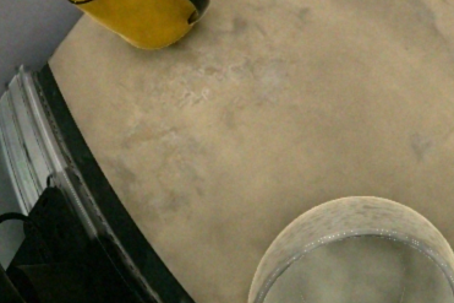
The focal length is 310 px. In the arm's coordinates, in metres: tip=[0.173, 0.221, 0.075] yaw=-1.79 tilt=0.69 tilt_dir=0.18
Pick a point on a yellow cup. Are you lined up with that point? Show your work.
Yellow cup: pixel (145, 4)
Where the gripper would land if lowered straight down: (255, 299)
Offset right in the picture ≈ -0.086 m
Offset up in the picture ≈ 0.159 m
Picture right, in the arm's axes = (cos(yaw), sin(yaw)) = (cos(-1.79), sin(-1.79)) = (-0.217, -0.976)
Picture up, in the arm's axes = (-sin(yaw), cos(yaw)) = (0.976, -0.217)
Move = offset right * picture right + offset up * picture up = -0.086 * (-0.217, -0.976) + 0.159 * (0.976, -0.217) = (0.174, 0.049) m
Target = tip + move = (0.173, 0.221) + (0.174, 0.049) = (0.347, 0.270) m
Length of the move = sqrt(0.174^2 + 0.049^2) = 0.181 m
Lined up (within 0.02 m)? 0.181 >= 0.02, so no
